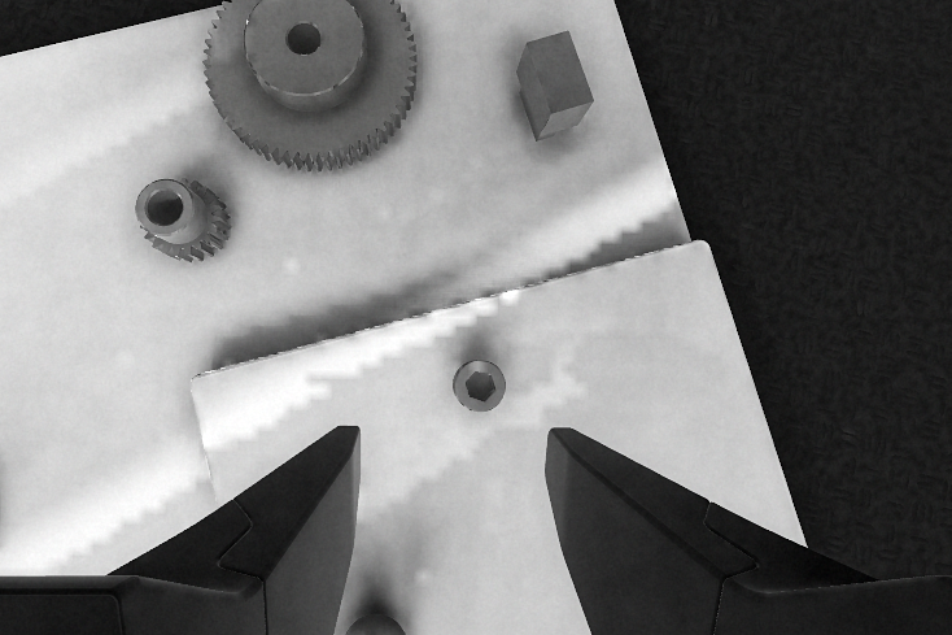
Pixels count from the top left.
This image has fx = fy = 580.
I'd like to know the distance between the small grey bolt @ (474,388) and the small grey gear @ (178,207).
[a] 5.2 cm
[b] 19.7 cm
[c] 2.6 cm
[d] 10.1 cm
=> [d] 10.1 cm
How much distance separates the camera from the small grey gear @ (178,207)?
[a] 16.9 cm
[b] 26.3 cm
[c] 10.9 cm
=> [a] 16.9 cm
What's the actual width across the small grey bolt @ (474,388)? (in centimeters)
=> 1.3 cm
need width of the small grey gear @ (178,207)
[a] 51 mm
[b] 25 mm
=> [b] 25 mm
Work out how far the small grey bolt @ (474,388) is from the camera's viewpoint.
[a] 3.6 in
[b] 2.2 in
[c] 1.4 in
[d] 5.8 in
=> [d] 5.8 in
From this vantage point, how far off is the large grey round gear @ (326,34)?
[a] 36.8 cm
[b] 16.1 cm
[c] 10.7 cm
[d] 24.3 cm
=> [b] 16.1 cm
